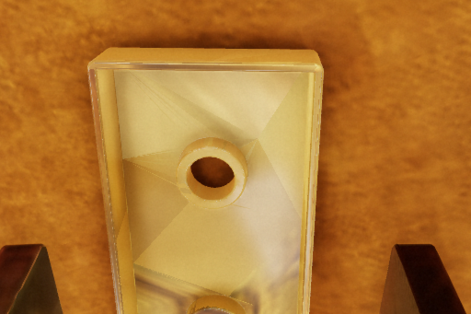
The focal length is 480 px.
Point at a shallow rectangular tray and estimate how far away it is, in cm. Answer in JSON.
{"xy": [238, 226], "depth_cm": 10.0}
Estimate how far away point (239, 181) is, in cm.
9.2
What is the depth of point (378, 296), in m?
0.107
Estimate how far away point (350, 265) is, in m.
0.105
